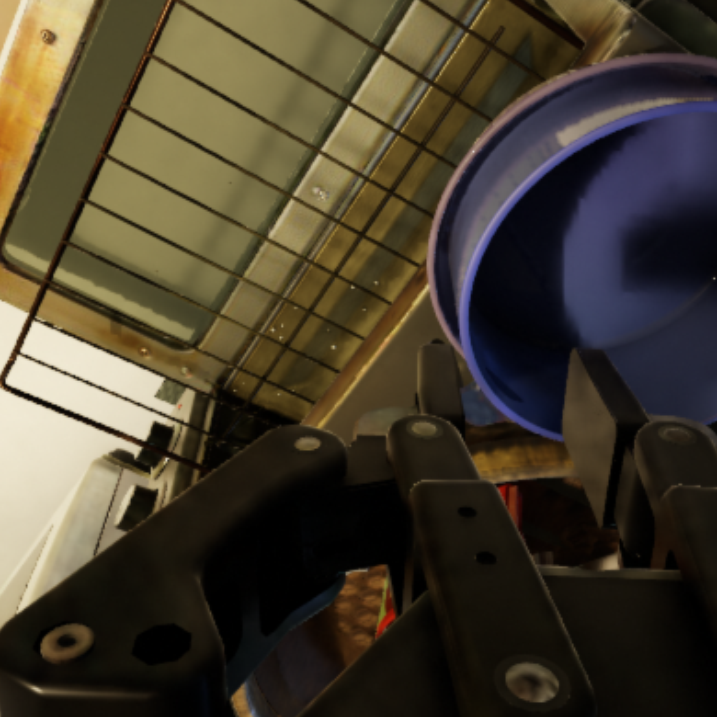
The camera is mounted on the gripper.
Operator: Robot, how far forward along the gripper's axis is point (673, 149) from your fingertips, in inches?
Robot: 3.4 in
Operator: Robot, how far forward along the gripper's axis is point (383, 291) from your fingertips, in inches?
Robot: 12.9 in
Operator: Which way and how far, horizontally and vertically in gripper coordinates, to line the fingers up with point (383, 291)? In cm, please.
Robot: 2.8 cm to the left / 8.5 cm down
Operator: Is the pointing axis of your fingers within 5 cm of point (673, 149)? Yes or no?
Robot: no
